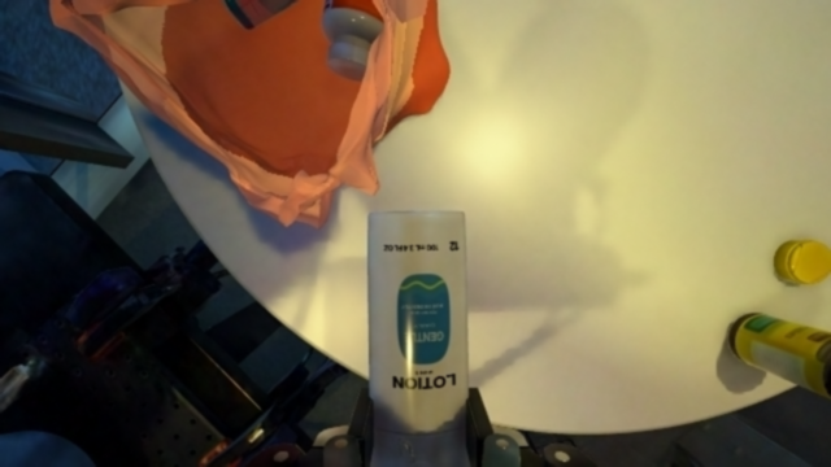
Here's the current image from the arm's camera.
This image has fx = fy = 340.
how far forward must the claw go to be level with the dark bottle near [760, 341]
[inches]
5.1 inches

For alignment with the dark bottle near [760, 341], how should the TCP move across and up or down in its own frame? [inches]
11.7 inches to the right / 0.7 inches down

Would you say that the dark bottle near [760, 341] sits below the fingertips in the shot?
no

